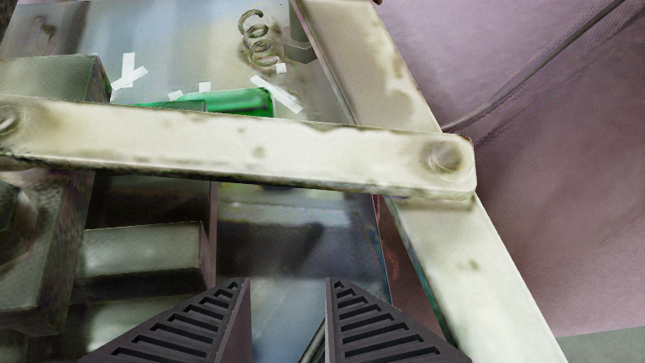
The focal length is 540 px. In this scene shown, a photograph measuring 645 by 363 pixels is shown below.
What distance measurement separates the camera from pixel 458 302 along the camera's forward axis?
124 mm

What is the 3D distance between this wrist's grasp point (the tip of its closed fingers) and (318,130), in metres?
0.050

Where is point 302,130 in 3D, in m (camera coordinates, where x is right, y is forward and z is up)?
(-0.005, 0.138, 0.013)

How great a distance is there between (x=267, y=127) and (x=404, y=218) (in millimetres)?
41

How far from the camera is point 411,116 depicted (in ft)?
0.496

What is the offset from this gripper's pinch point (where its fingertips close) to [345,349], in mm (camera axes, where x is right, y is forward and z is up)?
(13, -34, 6)

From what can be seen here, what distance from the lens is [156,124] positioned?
0.442ft

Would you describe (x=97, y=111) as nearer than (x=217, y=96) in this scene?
Yes

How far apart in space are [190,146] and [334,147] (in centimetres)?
3.5

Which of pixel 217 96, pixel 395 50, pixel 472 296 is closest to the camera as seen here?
pixel 472 296

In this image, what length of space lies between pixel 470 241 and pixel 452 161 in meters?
0.020

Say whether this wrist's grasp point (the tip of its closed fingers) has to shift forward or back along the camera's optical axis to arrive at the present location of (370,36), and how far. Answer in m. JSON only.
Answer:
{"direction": "forward", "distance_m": 0.032}

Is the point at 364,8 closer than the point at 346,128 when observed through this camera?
No

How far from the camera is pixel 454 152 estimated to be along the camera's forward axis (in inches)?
5.28

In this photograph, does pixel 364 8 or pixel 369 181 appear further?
pixel 364 8

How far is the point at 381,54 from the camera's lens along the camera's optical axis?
163mm

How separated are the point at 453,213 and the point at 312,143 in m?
0.039

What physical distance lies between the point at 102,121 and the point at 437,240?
0.286ft

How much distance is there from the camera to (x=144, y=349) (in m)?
0.101

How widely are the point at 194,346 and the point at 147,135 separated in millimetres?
56

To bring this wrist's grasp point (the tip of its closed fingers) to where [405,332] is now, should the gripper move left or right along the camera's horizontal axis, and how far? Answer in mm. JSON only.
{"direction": "right", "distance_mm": 25}

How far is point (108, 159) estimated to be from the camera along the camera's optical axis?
128 millimetres

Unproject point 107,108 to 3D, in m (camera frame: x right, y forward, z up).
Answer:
(-0.054, 0.136, 0.018)

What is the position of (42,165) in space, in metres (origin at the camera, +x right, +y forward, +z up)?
(-0.067, 0.129, 0.004)

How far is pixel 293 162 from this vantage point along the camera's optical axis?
0.132 m

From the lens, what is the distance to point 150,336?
0.105 meters

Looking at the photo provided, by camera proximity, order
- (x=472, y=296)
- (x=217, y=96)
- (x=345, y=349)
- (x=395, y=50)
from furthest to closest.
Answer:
1. (x=217, y=96)
2. (x=395, y=50)
3. (x=472, y=296)
4. (x=345, y=349)
